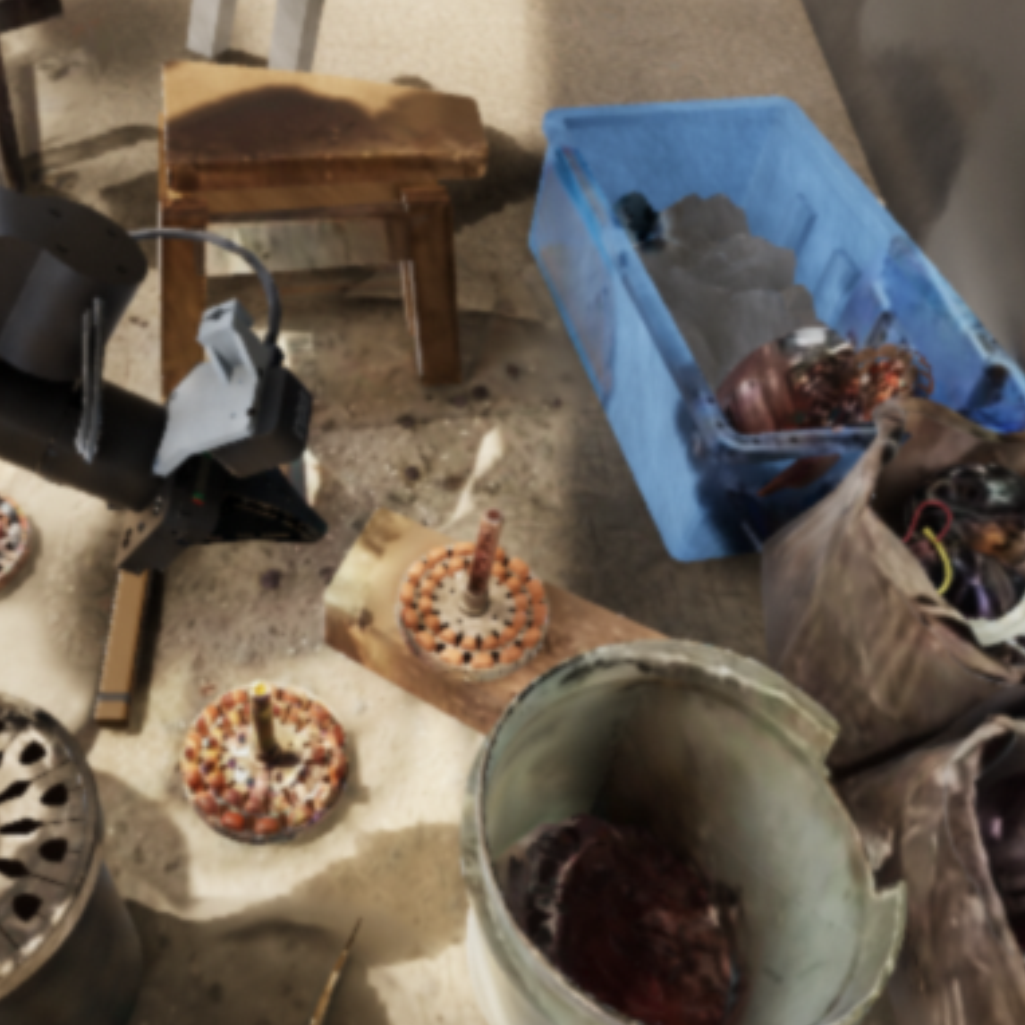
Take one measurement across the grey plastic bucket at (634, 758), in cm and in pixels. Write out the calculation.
Physical span ~ 23.7 cm
Opposite edges: (458, 849), (866, 849)
Apparent span = 866 - 458 = 408 px
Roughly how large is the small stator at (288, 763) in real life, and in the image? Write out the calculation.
Physical span ~ 13.3 cm
Opposite edges: (179, 763), (348, 763)
Apparent span = 348 - 179 = 169 px
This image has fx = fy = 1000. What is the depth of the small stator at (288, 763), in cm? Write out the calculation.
Distance = focal length * physical span / apparent span = 1000 * 13.3 / 169 = 78.7 cm
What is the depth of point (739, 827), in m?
0.685
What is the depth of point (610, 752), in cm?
70.0
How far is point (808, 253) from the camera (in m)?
1.156
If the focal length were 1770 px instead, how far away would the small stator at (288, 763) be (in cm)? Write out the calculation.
Distance = focal length * physical span / apparent span = 1770 * 13.3 / 169 = 139.3 cm
